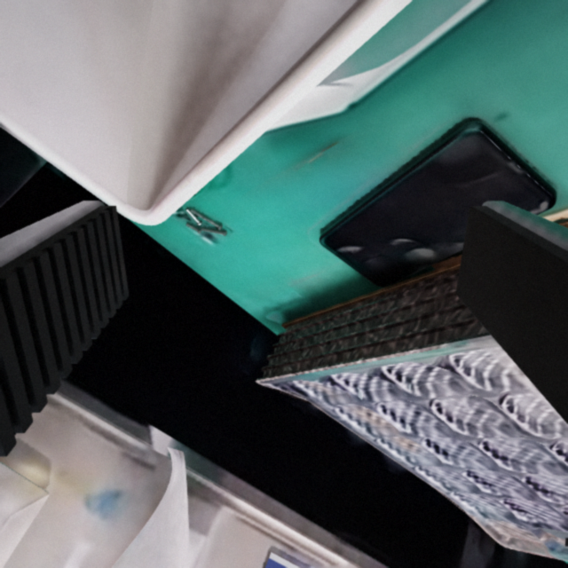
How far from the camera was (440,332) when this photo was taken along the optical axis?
12.73 inches

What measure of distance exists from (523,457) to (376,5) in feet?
1.520

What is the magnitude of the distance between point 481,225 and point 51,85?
0.244 meters

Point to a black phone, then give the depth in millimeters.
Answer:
(456, 177), 290 millimeters

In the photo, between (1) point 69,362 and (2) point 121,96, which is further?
(2) point 121,96

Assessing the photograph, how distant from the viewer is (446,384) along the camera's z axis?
397 millimetres

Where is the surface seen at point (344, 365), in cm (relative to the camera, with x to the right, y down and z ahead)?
(5.2, 7.0, 39.3)

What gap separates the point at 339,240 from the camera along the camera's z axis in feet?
1.262

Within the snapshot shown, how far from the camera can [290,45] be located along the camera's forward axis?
0.169 metres

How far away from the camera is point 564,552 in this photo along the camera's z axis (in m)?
0.591

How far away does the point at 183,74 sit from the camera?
10.14 inches

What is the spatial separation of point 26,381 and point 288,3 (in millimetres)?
225

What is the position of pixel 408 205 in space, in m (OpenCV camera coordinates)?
(0.089, -0.056, 0.324)

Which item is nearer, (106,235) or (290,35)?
(106,235)

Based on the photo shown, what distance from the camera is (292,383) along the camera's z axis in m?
0.526

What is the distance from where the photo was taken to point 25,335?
60 mm

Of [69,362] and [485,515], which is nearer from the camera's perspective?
[69,362]
